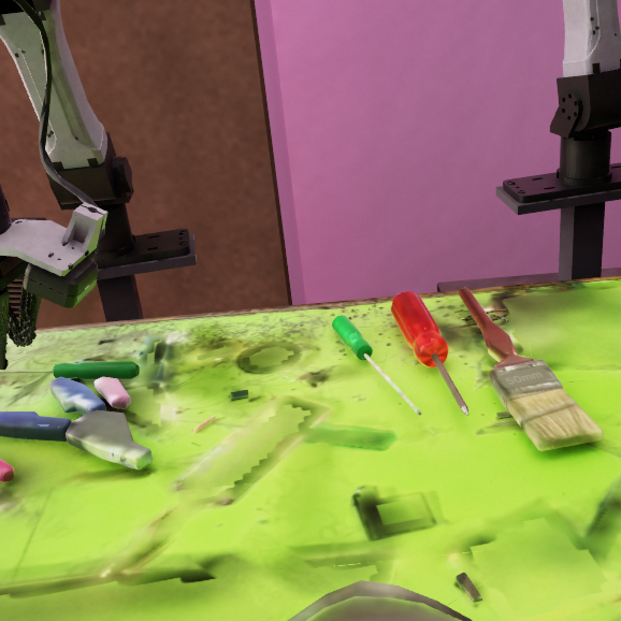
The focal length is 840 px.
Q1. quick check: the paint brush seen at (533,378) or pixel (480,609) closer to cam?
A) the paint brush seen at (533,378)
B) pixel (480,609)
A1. B

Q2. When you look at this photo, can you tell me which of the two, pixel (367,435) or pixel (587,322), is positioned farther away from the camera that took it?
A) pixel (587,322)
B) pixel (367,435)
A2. A

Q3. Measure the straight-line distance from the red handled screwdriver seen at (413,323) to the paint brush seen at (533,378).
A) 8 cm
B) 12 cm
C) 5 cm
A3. B

